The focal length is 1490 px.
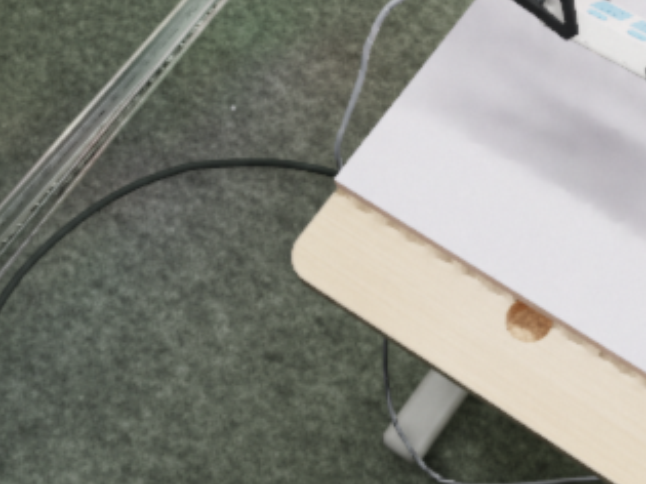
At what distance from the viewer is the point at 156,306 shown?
222.4 centimetres

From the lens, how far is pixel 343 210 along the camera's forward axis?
1.536 metres

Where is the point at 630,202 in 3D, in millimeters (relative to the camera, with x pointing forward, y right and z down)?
(1464, 304, -39)

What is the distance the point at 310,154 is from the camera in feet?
7.487

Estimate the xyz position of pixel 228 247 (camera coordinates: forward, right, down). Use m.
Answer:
(2.243, -0.141, 0.007)

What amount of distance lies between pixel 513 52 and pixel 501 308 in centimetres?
28.1

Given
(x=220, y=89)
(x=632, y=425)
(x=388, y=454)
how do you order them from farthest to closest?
(x=220, y=89)
(x=388, y=454)
(x=632, y=425)

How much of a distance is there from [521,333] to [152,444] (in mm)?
815

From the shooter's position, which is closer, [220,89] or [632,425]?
[632,425]

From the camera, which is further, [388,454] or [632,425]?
[388,454]

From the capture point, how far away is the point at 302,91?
2330 millimetres

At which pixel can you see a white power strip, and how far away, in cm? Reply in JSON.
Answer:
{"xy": [624, 44], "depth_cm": 128.1}

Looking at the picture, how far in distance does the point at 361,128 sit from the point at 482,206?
32.05 inches

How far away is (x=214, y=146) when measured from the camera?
7.602 feet

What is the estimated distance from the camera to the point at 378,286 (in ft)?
4.906

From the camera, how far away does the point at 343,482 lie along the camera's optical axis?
2069 millimetres

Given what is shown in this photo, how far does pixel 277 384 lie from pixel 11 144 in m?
0.609

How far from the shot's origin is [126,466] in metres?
2.133
